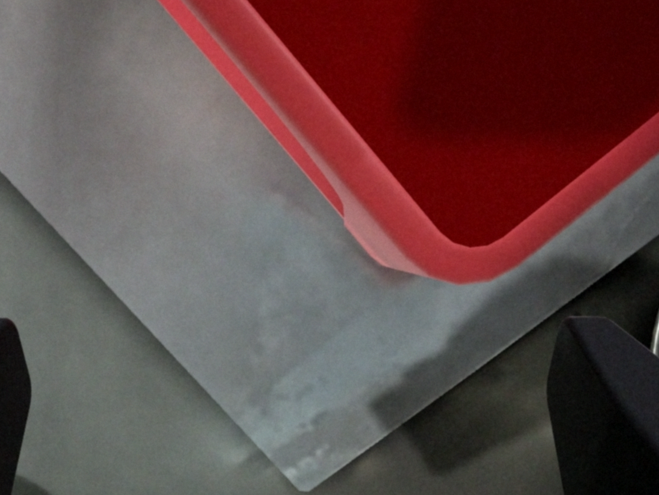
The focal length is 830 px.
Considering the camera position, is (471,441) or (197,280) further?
(471,441)

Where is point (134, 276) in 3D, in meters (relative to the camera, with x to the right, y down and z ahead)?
(-0.112, 0.016, 0.472)

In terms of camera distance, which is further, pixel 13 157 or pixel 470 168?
pixel 13 157

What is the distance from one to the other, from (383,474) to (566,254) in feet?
0.57

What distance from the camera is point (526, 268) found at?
474 millimetres

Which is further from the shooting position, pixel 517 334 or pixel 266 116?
pixel 517 334

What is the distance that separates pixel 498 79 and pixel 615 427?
0.15 meters

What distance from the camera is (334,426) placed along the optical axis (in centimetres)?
49.0

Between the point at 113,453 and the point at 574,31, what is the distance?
15.68 inches

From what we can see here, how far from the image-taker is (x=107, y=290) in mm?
486

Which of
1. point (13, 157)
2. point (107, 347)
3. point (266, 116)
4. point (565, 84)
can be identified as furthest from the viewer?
point (107, 347)

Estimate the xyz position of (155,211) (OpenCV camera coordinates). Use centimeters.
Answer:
(-9.8, -2.0, 46.5)

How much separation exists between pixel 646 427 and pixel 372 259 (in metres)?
0.41

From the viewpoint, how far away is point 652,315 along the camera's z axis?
1.617 feet

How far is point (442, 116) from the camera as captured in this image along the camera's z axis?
0.688ft

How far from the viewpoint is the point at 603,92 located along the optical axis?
0.21 meters

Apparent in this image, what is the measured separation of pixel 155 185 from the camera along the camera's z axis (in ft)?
1.52

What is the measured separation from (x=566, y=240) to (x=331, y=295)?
13.6 centimetres

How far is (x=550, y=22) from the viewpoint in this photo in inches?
8.10

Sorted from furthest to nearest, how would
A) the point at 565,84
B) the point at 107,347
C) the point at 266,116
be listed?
1. the point at 107,347
2. the point at 266,116
3. the point at 565,84

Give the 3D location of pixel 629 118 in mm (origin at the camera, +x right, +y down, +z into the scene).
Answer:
(75, -32, 209)

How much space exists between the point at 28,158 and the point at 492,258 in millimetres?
325

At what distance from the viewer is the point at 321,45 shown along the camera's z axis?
8.08 inches
